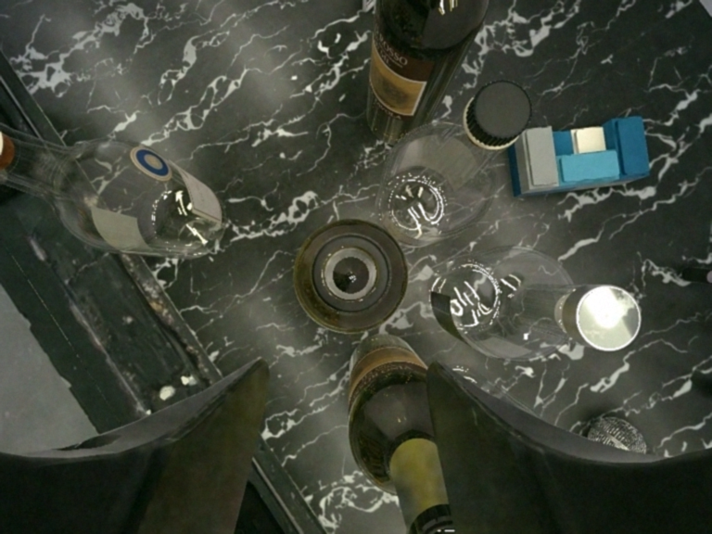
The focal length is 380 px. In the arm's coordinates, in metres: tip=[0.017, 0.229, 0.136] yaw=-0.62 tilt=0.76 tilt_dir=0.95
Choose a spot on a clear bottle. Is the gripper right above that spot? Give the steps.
Clear bottle: pixel (526, 301)
Going straight down, the gripper lands at: (348, 325)
Offset right in the picture ≈ 0.114 m
Offset up in the picture ≈ 0.015 m
Picture right, in the arm's axes = (cos(yaw), sin(yaw)) = (cos(-0.62), sin(-0.62)) = (0.814, -0.581)
Picture up, in the arm's axes = (-sin(yaw), cos(yaw)) = (0.581, 0.814)
Move = offset right * picture right + offset up * picture up = 0.114 * (0.814, -0.581) + 0.015 * (0.581, 0.814) = (0.102, -0.054) m
Goal = tip + move = (0.017, 0.229) + (0.102, -0.054) = (0.119, 0.175) m
Length of the move = sqrt(0.102^2 + (-0.054)^2) = 0.115 m
Lined up (within 0.02 m)? 0.115 >= 0.02, so no
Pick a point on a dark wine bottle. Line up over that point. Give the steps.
Dark wine bottle: pixel (350, 266)
Going straight down, the gripper lands at: (348, 325)
Offset right in the picture ≈ 0.000 m
Offset up in the picture ≈ 0.041 m
Picture right, in the arm's axes = (cos(yaw), sin(yaw)) = (cos(-0.62), sin(-0.62)) = (0.814, -0.581)
Picture up, in the arm's axes = (-sin(yaw), cos(yaw)) = (0.581, 0.814)
Move = offset right * picture right + offset up * picture up = 0.000 * (0.814, -0.581) + 0.041 * (0.581, 0.814) = (0.024, 0.033) m
Goal = tip + move = (0.017, 0.229) + (0.024, 0.033) = (0.041, 0.262) m
Length of the move = sqrt(0.024^2 + 0.033^2) = 0.041 m
Lined up before moving (within 0.02 m)? 0.041 >= 0.02, so no
